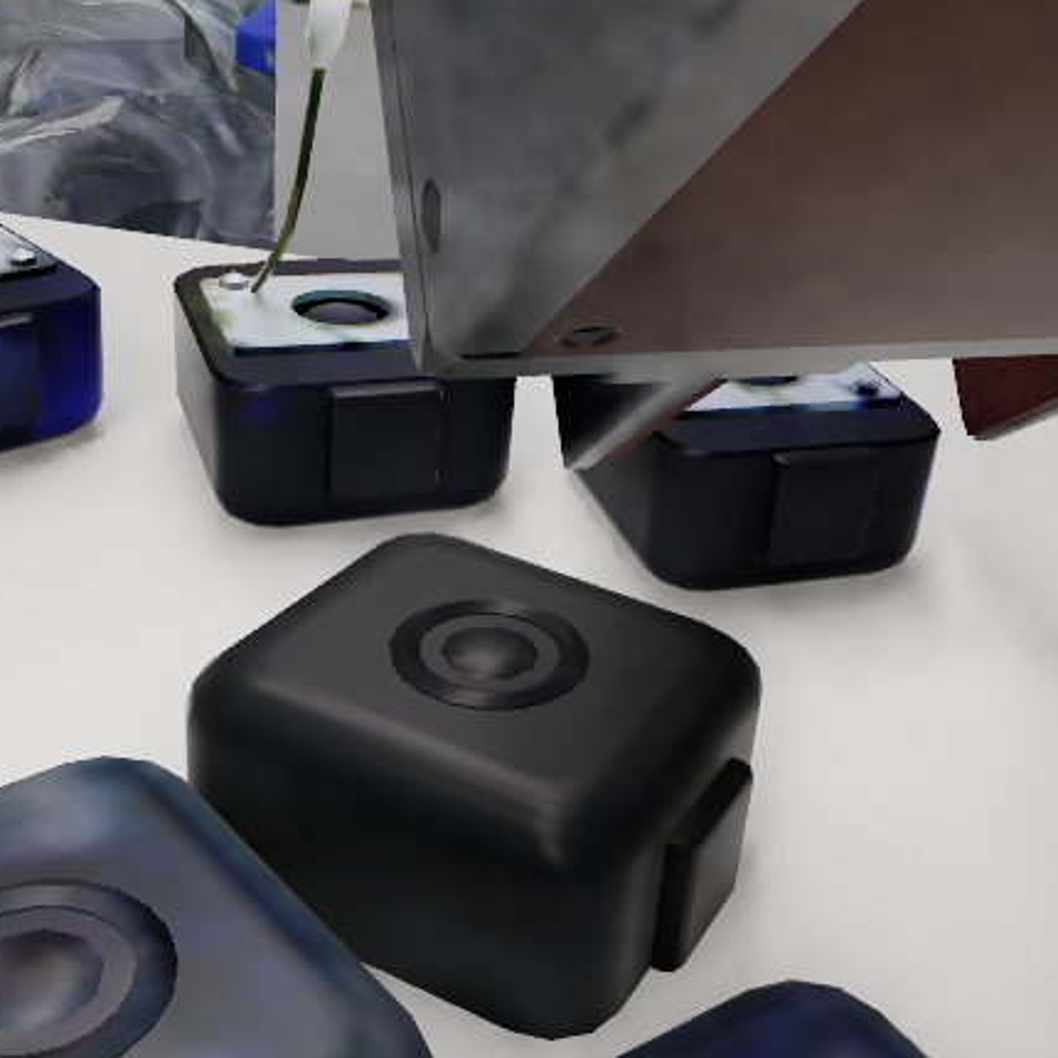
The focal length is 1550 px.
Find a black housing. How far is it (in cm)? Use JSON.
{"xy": [586, 744], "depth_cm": 15.1}
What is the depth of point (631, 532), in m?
0.229
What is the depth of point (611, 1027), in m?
0.152
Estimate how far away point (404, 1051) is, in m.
0.116
